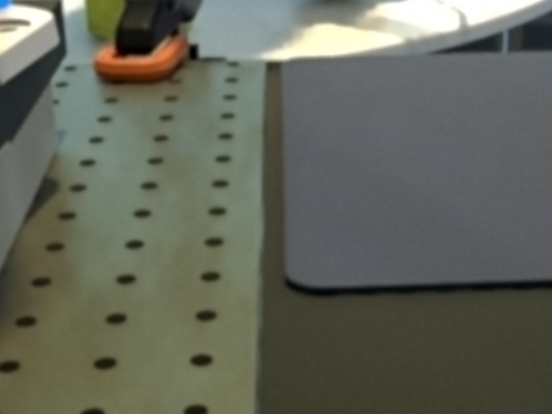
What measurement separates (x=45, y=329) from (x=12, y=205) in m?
0.067

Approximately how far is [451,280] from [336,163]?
0.112m

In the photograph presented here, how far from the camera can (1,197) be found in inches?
15.68

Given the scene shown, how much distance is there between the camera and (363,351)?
1.203 feet

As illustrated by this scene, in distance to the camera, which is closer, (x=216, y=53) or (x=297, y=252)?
(x=297, y=252)

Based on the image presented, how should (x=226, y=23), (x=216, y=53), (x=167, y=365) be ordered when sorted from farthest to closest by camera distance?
(x=226, y=23) → (x=216, y=53) → (x=167, y=365)

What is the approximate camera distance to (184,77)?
582 millimetres

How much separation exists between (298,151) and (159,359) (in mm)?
188

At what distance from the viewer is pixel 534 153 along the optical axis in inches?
19.78

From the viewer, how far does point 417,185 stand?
0.475 m

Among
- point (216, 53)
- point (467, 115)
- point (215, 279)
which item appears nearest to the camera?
point (215, 279)

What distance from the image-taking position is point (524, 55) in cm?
63.2

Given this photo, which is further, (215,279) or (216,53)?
(216,53)

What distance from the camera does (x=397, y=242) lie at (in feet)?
1.404

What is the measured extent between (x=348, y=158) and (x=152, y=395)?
20.1 cm

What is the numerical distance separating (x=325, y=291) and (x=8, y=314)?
9.8 cm

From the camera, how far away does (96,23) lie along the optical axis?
884mm

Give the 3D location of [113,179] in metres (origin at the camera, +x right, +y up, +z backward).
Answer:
(-0.059, 0.010, -0.465)

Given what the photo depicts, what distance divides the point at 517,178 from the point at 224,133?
11.9 cm

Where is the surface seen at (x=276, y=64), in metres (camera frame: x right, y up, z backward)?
(0.000, 0.072, -0.642)

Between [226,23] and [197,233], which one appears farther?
[226,23]

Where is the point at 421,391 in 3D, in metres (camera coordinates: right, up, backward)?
(0.040, -0.050, -0.345)

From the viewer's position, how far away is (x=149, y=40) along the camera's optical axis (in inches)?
22.90
